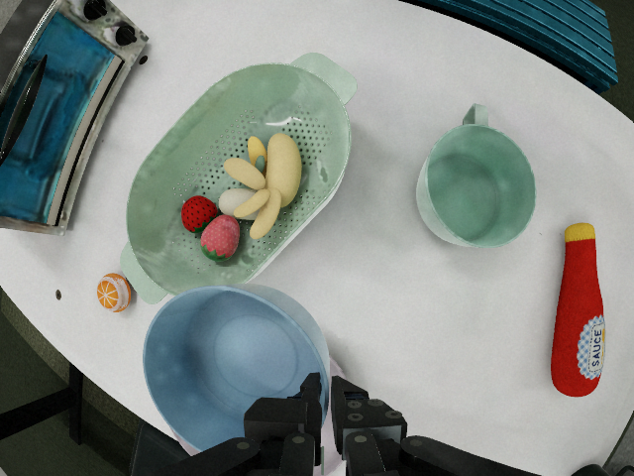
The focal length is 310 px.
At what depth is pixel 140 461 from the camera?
31.19 inches

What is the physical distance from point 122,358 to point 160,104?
397mm

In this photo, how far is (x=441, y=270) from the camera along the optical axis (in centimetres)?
34.0

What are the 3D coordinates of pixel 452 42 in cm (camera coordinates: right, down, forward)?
(19.8, -28.7, 35.4)

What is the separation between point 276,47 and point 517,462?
72.1 cm

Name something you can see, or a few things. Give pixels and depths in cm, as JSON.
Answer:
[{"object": "peeled banana", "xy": [272, 178], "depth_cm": 32.5}, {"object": "red ketchup bottle", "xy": [568, 359], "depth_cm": 26.1}, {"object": "red strawberry", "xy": [198, 212], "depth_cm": 33.2}, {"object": "pink strawberry", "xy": [219, 239], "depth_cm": 32.6}, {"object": "toy orange", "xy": [117, 294], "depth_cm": 35.2}, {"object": "green cup", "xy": [472, 202], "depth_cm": 33.6}]

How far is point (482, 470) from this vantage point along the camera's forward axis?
2.44 inches

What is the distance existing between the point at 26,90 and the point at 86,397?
4.732ft

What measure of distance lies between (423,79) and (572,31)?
369mm

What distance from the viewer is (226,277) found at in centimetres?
34.3

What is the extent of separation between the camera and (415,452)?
77mm

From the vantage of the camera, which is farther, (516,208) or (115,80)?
(115,80)

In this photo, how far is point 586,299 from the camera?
0.26m

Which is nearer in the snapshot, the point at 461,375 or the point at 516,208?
the point at 516,208

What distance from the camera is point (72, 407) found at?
1.00 meters

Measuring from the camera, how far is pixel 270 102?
1.125 feet

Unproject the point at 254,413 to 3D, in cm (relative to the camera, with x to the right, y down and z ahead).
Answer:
(-2.6, 7.1, 10.9)

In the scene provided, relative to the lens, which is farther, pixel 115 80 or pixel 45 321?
pixel 45 321
